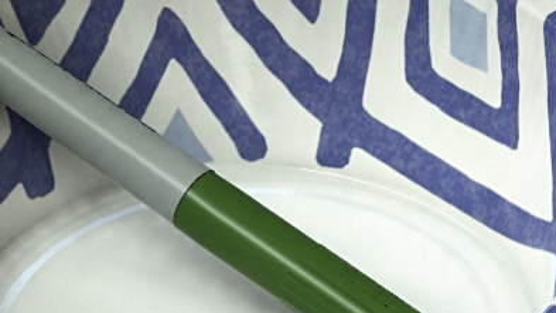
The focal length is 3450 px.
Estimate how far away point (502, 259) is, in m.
0.609
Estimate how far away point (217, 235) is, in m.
0.577
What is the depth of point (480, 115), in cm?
61.5
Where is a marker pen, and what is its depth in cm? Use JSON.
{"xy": [71, 122], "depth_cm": 58.5}
